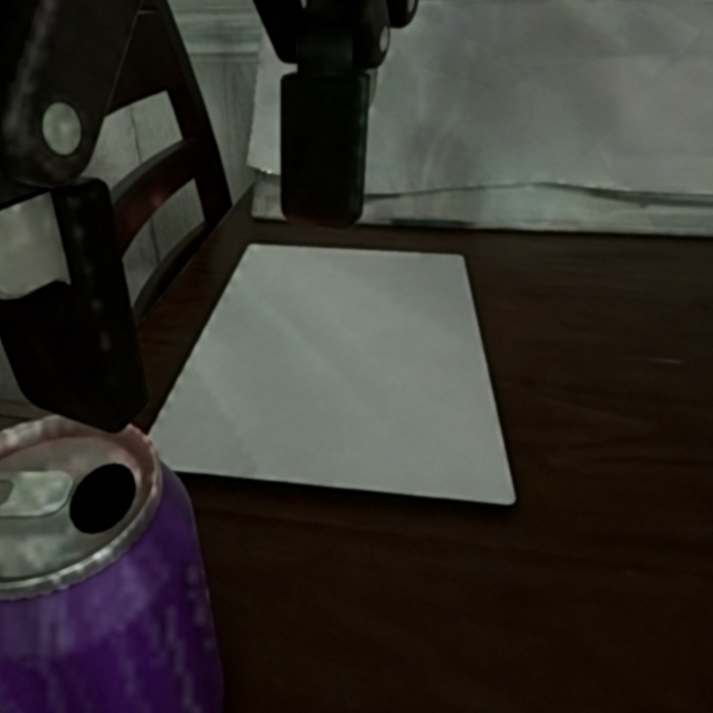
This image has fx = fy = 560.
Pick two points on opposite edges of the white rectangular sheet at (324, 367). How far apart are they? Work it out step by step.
True span ≈ 19.9 cm
Edges: (191, 354), (491, 385)
Apparent span = √((491 - 191)² + (385 - 354)²) = 302 px
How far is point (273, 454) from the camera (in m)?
0.305
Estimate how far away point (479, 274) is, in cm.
49.6
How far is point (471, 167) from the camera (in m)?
0.575
